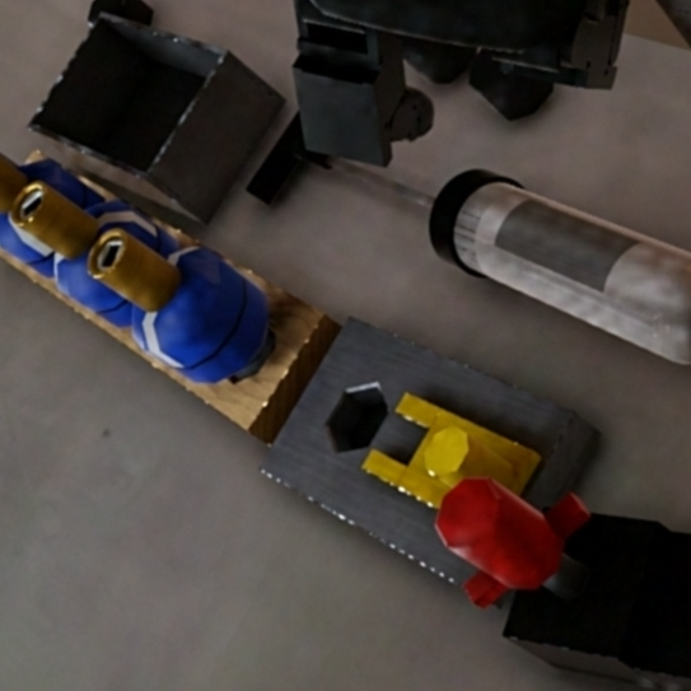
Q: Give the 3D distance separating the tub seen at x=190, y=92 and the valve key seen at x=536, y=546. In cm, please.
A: ~41.3 centimeters
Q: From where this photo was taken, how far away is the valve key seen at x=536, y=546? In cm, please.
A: ~48.5 centimeters
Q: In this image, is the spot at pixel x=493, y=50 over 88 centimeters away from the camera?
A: No
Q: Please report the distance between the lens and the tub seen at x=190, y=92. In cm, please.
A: ~82.9 centimeters
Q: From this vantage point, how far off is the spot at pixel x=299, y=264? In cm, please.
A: ~71.9 centimeters
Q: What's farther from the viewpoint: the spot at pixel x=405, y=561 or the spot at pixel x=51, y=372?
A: The spot at pixel x=51, y=372
